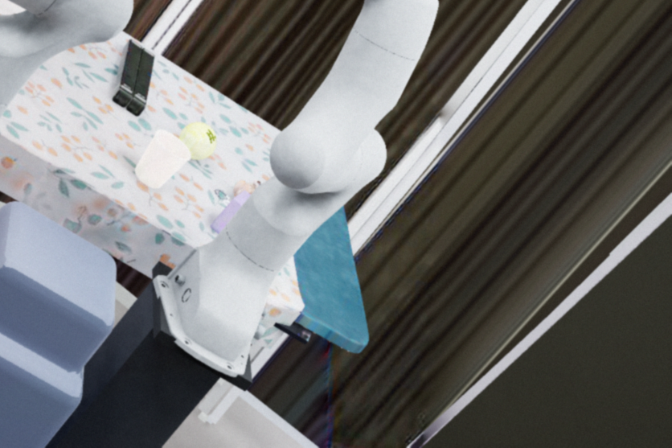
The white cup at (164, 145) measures 6 cm across.
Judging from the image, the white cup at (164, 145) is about 10 cm long.
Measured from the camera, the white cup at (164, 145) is 330 cm away.
